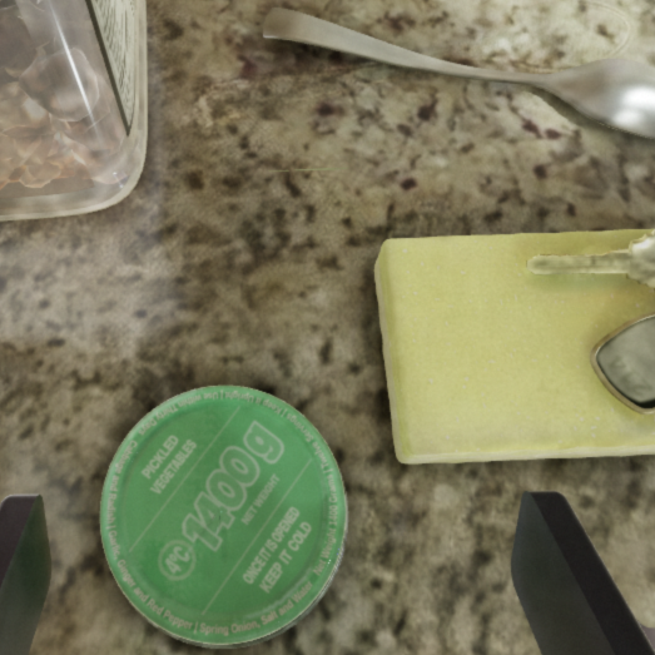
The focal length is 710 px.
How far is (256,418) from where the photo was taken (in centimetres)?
21.4

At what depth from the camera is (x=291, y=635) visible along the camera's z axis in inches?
8.29

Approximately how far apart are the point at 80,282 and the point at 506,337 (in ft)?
0.47

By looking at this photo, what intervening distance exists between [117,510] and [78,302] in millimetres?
75

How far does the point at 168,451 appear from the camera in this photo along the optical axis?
20.8cm

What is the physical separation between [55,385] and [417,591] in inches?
5.08

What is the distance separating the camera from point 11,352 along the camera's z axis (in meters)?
0.23

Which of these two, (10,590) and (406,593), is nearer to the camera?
(10,590)

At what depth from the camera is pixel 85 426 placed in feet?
0.73

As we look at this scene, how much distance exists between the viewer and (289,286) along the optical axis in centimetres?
24.6

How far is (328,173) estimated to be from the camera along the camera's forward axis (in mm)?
262

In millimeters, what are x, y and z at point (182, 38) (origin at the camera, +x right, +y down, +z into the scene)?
(-60, -119, 277)

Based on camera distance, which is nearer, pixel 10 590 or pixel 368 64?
pixel 10 590

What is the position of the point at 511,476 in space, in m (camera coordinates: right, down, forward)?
(0.056, 0.045, 0.231)

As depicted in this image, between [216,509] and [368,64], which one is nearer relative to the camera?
[216,509]

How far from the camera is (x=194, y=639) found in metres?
0.19

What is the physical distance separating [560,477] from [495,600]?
0.04 m
